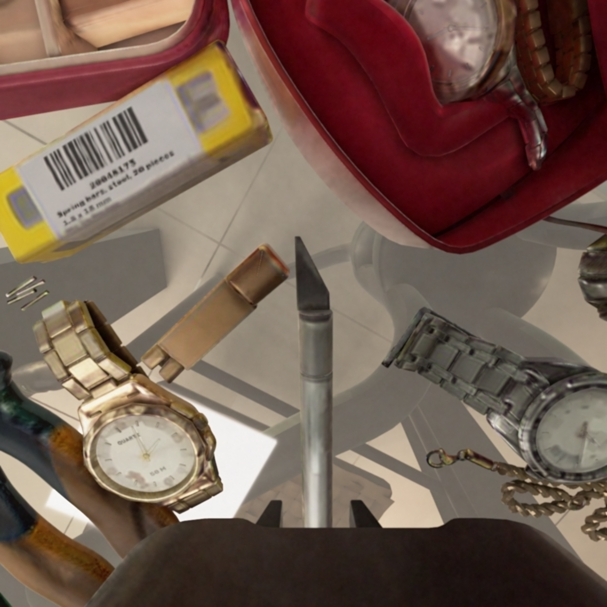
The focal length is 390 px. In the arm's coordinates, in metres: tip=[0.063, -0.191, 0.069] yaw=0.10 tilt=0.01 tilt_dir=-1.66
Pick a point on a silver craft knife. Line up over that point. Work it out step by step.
Silver craft knife: pixel (316, 304)
Where the gripper would land: (314, 479)
Offset right in the image ≈ 0.000 m
Offset up in the image ≈ 0.069 m
Image right, in the arm's axes = (cos(yaw), sin(yaw)) = (cos(0.10), sin(0.10)) = (0.995, 0.100)
Image up, in the arm's axes = (-sin(yaw), cos(yaw)) = (-0.100, 0.995)
Move = offset right · image right + offset up · image up = 0.000 · (0.995, 0.100) + 0.069 · (-0.100, 0.995) = (-0.007, 0.069) m
Target = tip + move = (0.063, -0.191) + (-0.007, 0.069) = (0.056, -0.122) m
Length of the move = √((-0.007)² + 0.069²) = 0.069 m
Lined up before the move (within 0.02 m)? 0.069 ≥ 0.02, so no
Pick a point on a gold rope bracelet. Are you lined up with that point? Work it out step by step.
Gold rope bracelet: pixel (531, 486)
Where the gripper would land: (314, 479)
Offset right in the image ≈ 0.091 m
Offset up in the image ≈ -0.011 m
Image right, in the arm's axes = (cos(yaw), sin(yaw)) = (cos(0.10), sin(0.10)) = (0.995, 0.100)
Image up, in the arm's axes = (-sin(yaw), cos(yaw)) = (-0.100, 0.995)
Move = offset right · image right + offset up · image up = 0.091 · (0.995, 0.100) + (-0.011) · (-0.100, 0.995) = (0.092, -0.002) m
Target = tip + move = (0.063, -0.191) + (0.092, -0.002) = (0.155, -0.193) m
Length of the move = √(0.092² + (-0.002)²) = 0.092 m
Lined up (within 0.02 m)? 0.092 ≥ 0.02, so no
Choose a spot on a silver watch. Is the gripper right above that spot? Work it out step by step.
Silver watch: pixel (567, 422)
Where the gripper would land: (314, 479)
Offset right in the image ≈ 0.088 m
Offset up in the image ≈ 0.030 m
Image right, in the arm's axes = (cos(yaw), sin(yaw)) = (cos(0.10), sin(0.10)) = (0.995, 0.100)
Image up, in the arm's axes = (-sin(yaw), cos(yaw)) = (-0.100, 0.995)
Move = offset right · image right + offset up · image up = 0.088 · (0.995, 0.100) + 0.030 · (-0.100, 0.995) = (0.085, 0.039) m
Target = tip + move = (0.063, -0.191) + (0.085, 0.039) = (0.148, -0.152) m
Length of the move = √(0.085² + 0.039²) = 0.094 m
Lined up (within 0.02 m)? 0.094 ≥ 0.02, so no
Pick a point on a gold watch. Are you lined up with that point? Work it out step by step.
Gold watch: pixel (139, 460)
Where the gripper would land: (314, 479)
Offset right in the image ≈ -0.066 m
Offset up in the image ≈ 0.012 m
Image right, in the arm's axes = (cos(yaw), sin(yaw)) = (cos(0.10), sin(0.10)) = (0.995, 0.100)
Image up, in the arm's axes = (-sin(yaw), cos(yaw)) = (-0.100, 0.995)
Move = offset right · image right + offset up · image up = -0.066 · (0.995, 0.100) + 0.012 · (-0.100, 0.995) = (-0.067, 0.005) m
Target = tip + move = (0.063, -0.191) + (-0.067, 0.005) = (-0.004, -0.186) m
Length of the move = √((-0.067)² + 0.005²) = 0.067 m
Lined up (within 0.02 m)? 0.067 ≥ 0.02, so no
